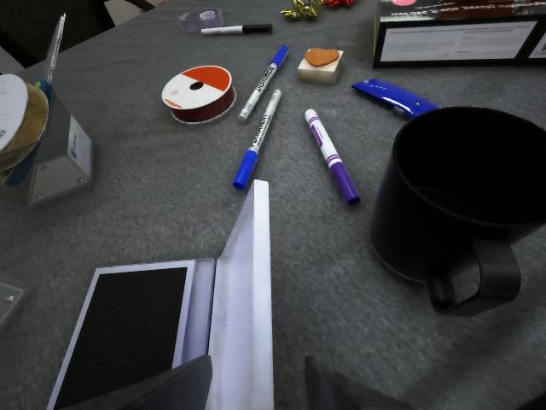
[request] I'm trying to tell which is farther from the camera, the clear box at (37, 162) or the permanent marker at (270, 74).
[reply] permanent marker
[request] I'm trying to tell which is farther from the camera, the surface at (508, 344) or the block at (315, 69).
[reply] block at (315, 69)
[request] I'm trying to tell which is farther from the camera, the black cup at (436, 168) or the purple marker at (310, 114).
[reply] purple marker
[request] I'm trying to tell which is farther from the camera, the surface at (121, 358) or the blue utility knife at (405, 99).
[reply] blue utility knife at (405, 99)
[request] I'm trying to tell which is farther from the camera, the surface at (429, 306) or the surface at (229, 159).
[reply] surface at (229, 159)
